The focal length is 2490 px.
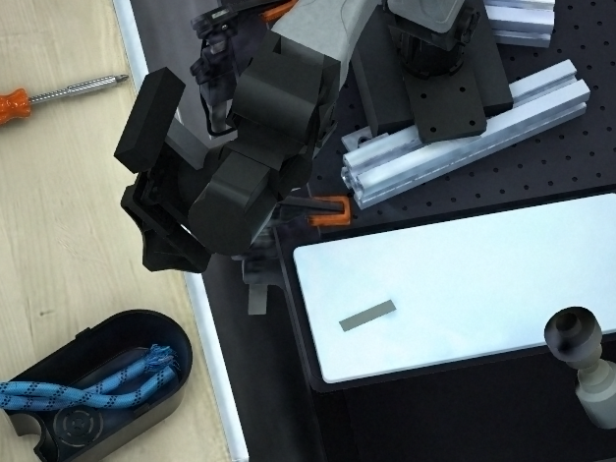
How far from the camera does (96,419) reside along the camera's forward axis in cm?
224.5

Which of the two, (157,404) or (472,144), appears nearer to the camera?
(157,404)

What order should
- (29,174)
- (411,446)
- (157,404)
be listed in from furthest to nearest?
1. (411,446)
2. (29,174)
3. (157,404)

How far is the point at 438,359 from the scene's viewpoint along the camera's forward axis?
2.429 metres

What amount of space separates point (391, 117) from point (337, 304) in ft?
0.648

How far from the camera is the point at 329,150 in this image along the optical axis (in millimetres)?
2534

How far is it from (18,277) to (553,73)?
0.601m

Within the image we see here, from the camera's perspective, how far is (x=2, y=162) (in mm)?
2374

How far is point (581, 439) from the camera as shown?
10.052ft

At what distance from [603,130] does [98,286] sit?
0.577 meters

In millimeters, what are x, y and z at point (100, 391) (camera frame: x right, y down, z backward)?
(-187, 145, -2241)

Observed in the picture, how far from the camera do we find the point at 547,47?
8.541ft

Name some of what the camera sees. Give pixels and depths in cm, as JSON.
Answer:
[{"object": "blue rope", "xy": [140, 395], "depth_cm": 224.4}, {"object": "white rectangular slab", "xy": [392, 294], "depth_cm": 246.1}]

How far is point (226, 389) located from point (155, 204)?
0.290 m

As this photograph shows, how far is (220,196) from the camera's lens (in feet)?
6.495

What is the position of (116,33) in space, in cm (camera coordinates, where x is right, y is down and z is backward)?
(-18.8, -19.4, -244.9)

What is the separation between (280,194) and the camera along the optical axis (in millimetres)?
2026
